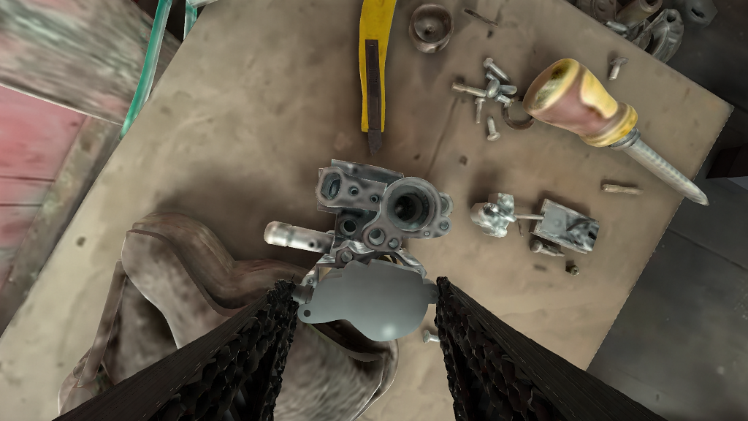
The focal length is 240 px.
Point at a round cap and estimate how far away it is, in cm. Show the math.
Pixel: (426, 30)
Opposite edges: (411, 17), (449, 37)
Size in the image = √((449 - 411)² + (37 - 17)²) = 43 px
Physical size ≈ 2.7 cm
Depth = focal length · physical size / size in the image = 240 · 2.7 / 43 = 15.1 cm
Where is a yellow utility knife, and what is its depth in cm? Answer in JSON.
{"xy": [370, 23], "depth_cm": 14.6}
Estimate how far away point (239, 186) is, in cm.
15.4
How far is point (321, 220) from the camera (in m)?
0.156
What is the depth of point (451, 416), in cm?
16.0
